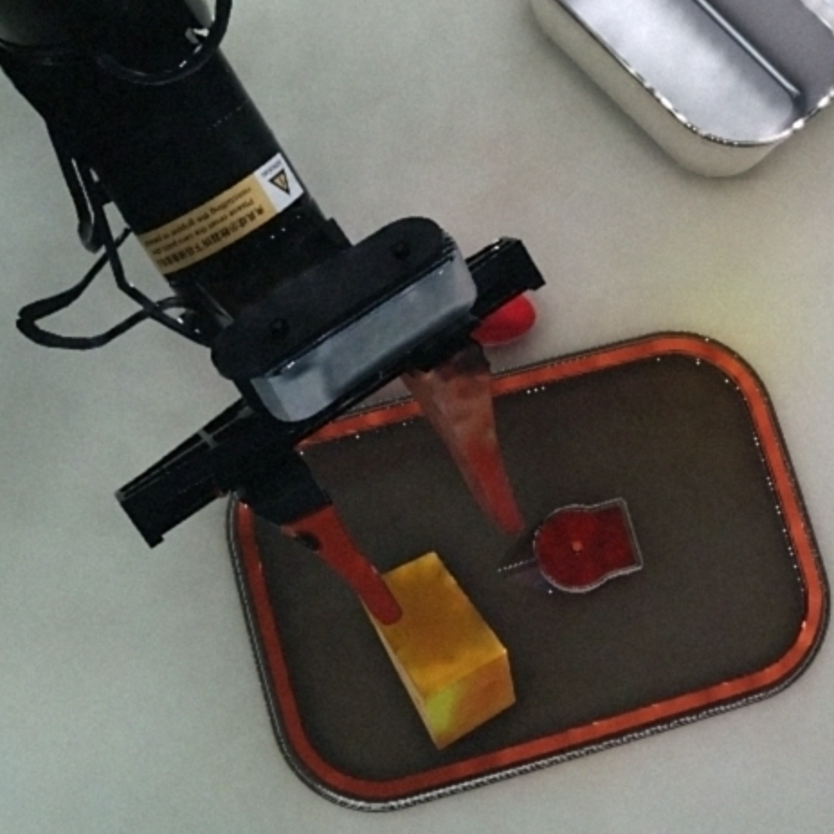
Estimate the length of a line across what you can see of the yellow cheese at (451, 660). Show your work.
Actual size: about 6.9 cm
Endpoints: (402, 565), (483, 722)
Size in pixels = sqrt((483 - 402)^2 + (722 - 565)^2) = 177 px
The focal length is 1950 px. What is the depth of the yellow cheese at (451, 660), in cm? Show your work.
Depth = focal length * actual size / size in pixels = 1950 * 6.9 / 177 = 76.0 cm
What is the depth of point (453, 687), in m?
0.717
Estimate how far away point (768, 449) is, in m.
0.793
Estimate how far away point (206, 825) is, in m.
0.736
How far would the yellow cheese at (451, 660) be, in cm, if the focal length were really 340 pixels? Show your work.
Depth = focal length * actual size / size in pixels = 340 * 6.9 / 177 = 13.3 cm
